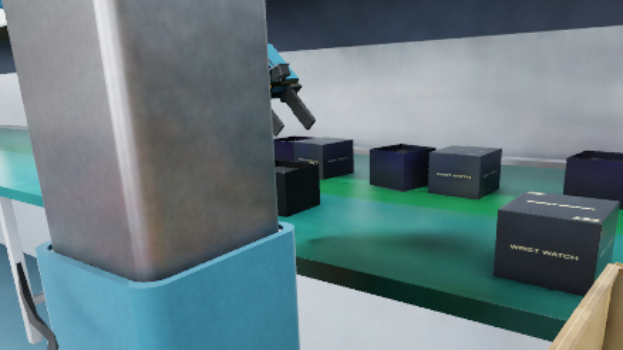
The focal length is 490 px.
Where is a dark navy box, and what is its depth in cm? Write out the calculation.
Location: (475, 171)
Edge pixels: (428, 169), (500, 174)
Apparent size = √((500 - 428)² + (174 - 169)²) = 72 px
Actual size ≈ 12.7 cm
Depth = focal length × actual size / apparent size = 490 × 12.7 / 72 = 86.4 cm
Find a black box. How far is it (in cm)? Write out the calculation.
Location: (568, 234)
Edge pixels: (496, 235), (612, 250)
Apparent size = √((612 - 496)² + (250 - 235)²) = 117 px
Actual size ≈ 11.7 cm
Depth = focal length × actual size / apparent size = 490 × 11.7 / 117 = 49.0 cm
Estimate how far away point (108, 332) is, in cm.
30.7
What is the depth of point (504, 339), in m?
1.22
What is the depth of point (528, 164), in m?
1.06
